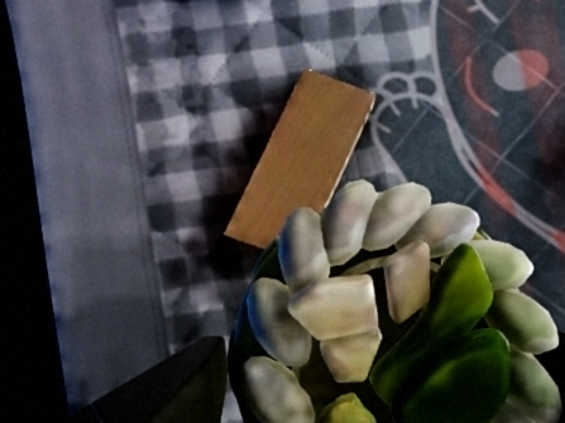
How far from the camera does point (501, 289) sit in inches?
3.42

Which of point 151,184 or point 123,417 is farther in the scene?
point 151,184

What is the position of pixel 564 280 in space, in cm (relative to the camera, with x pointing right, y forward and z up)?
(10.8, 18.8, -2.7)

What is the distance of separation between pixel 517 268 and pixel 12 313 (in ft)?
2.732

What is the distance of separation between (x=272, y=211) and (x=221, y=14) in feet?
0.258

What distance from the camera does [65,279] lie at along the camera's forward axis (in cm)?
20.4

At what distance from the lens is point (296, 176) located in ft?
0.608

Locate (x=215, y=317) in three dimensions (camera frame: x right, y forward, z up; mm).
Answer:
(-23, 198, -40)

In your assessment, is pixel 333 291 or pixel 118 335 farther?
pixel 118 335

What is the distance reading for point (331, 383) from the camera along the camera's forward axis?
0.294 ft

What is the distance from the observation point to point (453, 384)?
79mm

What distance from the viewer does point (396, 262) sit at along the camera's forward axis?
8.2cm

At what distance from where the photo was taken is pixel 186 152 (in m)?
0.205

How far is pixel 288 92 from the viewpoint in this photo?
204 millimetres

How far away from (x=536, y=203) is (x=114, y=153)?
0.159 metres

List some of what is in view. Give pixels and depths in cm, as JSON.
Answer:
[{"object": "light tan block", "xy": [333, 119], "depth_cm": 18.6}]

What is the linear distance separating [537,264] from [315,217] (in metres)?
0.136
